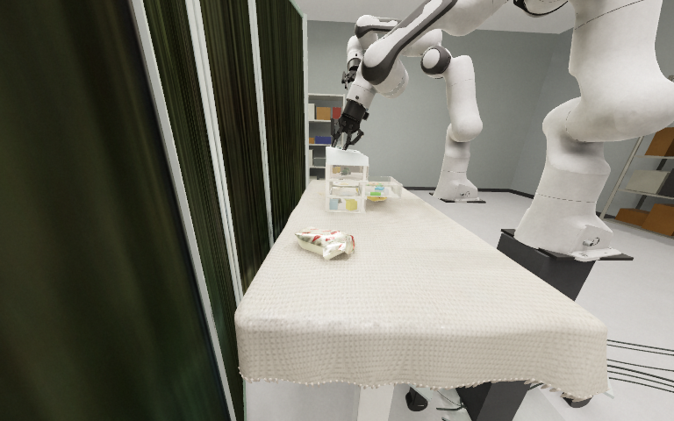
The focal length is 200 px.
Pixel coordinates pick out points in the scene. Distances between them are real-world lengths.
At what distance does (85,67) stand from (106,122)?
4.7 centimetres

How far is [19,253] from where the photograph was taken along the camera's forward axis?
16.0 centimetres

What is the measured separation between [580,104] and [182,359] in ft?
3.088

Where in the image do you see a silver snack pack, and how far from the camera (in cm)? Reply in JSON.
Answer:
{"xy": [330, 242], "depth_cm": 46.1}

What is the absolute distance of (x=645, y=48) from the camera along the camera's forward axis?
381mm

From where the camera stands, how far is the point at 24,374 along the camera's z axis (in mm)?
167

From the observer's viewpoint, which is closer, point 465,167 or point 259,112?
point 465,167

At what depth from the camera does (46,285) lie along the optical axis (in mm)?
175

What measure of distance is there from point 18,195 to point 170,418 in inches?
14.48

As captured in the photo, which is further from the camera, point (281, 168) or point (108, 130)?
point (281, 168)

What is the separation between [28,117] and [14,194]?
6.3 cm

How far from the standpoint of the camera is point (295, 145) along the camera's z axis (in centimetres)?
158.1

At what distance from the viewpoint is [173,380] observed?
0.308 m

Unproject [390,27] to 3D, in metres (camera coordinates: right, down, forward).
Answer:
(0.248, -0.842, 0.914)

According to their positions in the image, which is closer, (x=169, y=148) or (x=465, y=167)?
(x=169, y=148)

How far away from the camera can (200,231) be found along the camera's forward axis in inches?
16.78

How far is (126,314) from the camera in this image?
9.37 inches

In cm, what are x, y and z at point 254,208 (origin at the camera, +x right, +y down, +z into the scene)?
(-46.8, -1.3, 113.3)
